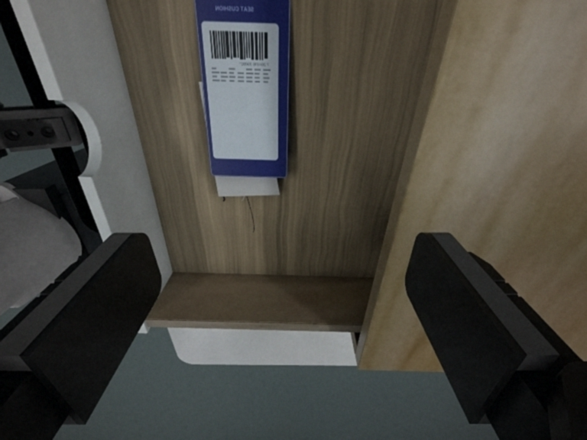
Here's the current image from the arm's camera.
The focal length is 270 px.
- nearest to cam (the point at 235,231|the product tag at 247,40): The product tag at 247,40.
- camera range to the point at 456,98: 114 mm.
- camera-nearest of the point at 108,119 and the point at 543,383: The point at 543,383.
